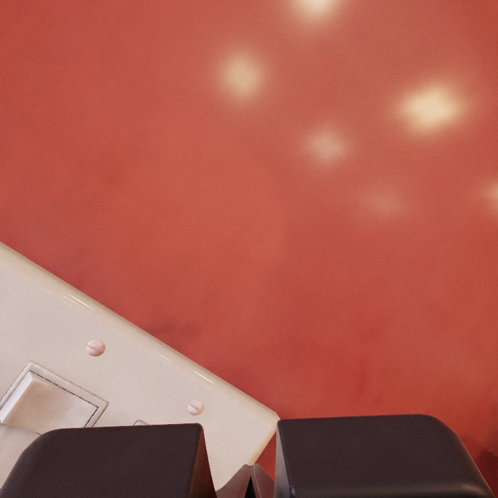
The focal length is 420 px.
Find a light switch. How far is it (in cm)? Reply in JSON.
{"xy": [63, 410], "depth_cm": 15.7}
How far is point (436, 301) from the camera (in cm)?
20.9
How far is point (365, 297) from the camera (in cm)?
19.8
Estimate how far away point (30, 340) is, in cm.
15.2
